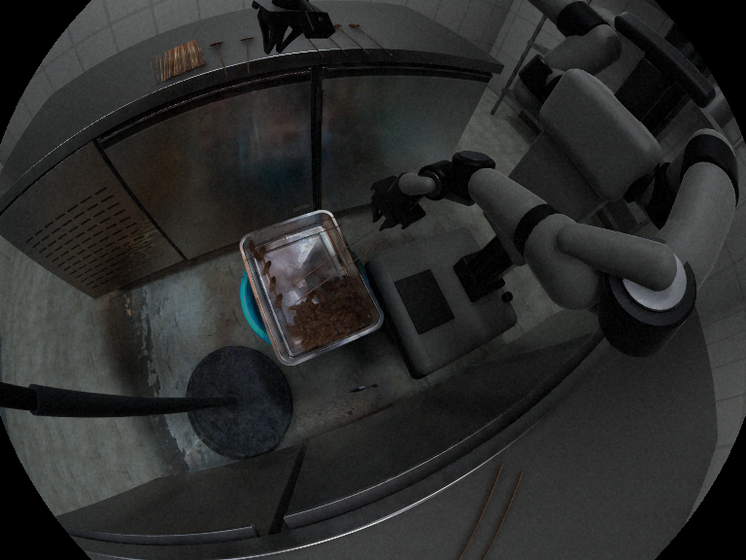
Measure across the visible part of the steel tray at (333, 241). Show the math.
Real size ≈ 29.2 cm
Edges: (257, 305), (357, 263)
Size in pixels = √((357 − 257)² + (305 − 263)²) = 108 px
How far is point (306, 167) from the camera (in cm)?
81.6
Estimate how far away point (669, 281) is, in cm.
10.7
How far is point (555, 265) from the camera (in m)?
0.193
